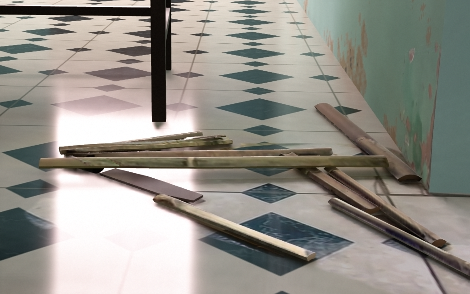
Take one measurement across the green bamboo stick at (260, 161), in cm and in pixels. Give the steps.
True size ≈ 47.1 cm
Endpoints: (39, 163), (388, 161)
Size in the image = sqrt((388 - 39)^2 + (163 - 161)^2) = 349 px
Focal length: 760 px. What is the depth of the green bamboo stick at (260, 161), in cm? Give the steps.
Depth = focal length * true size / size in the image = 760 * 47.1 / 349 = 102.6 cm
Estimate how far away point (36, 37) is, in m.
2.15
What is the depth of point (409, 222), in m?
0.86
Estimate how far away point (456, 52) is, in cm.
94.0
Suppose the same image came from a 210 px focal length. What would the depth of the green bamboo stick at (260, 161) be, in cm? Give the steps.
Depth = focal length * true size / size in the image = 210 * 47.1 / 349 = 28.3 cm
